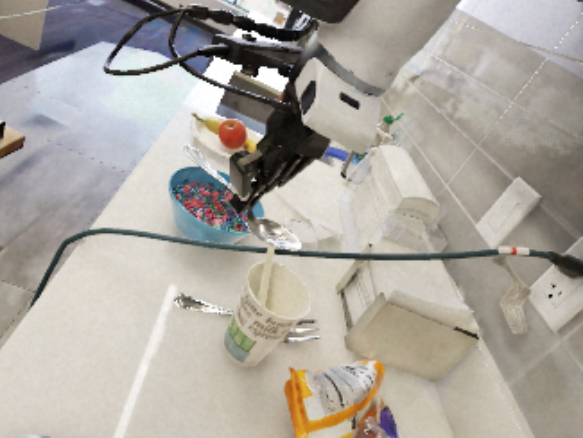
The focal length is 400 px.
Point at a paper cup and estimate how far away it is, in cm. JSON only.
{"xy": [255, 343], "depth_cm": 48.4}
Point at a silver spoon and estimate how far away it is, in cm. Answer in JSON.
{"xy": [257, 223], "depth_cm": 49.9}
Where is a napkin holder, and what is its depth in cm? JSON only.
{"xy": [415, 345], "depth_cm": 60.6}
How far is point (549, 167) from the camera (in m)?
0.629
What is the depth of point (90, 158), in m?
2.212
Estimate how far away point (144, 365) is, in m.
0.458
